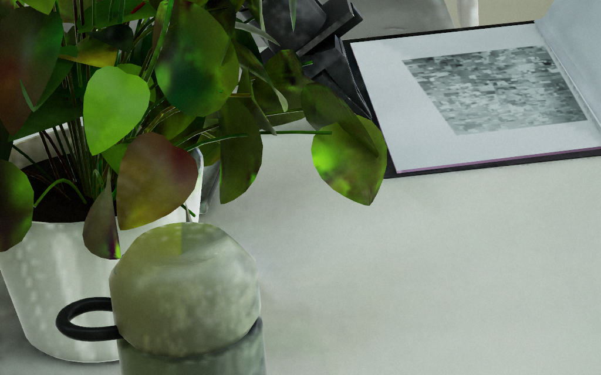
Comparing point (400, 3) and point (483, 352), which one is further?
point (400, 3)

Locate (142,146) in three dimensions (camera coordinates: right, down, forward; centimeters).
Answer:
(-10.3, -2.7, 123.8)

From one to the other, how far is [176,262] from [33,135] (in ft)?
2.483

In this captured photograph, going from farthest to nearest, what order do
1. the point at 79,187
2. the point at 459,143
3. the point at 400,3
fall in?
the point at 400,3 > the point at 459,143 > the point at 79,187

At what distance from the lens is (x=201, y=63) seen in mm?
1238

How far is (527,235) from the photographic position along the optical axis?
1.485 metres

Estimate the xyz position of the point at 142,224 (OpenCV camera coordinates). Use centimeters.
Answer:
(-10.2, 2.4, 122.6)

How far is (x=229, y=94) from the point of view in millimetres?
1231

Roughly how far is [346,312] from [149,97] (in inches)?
9.24

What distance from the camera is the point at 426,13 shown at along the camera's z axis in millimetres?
2718

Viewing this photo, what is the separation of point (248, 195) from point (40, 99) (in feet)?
1.232

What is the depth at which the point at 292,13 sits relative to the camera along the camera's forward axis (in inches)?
55.46

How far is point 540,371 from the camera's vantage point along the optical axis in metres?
1.305

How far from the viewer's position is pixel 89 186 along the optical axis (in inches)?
52.83

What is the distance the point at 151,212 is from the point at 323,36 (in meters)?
0.447

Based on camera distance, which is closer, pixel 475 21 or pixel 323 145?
pixel 323 145

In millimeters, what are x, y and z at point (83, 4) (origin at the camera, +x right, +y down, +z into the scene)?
(-153, -129, 1344)

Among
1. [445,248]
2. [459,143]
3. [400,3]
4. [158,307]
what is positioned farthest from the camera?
[400,3]

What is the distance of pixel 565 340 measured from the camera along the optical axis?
133.9 cm

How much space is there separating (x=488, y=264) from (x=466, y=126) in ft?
0.811

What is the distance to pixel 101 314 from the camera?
132.8 cm

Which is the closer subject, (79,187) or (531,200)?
(79,187)

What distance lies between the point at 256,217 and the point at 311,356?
0.749 ft
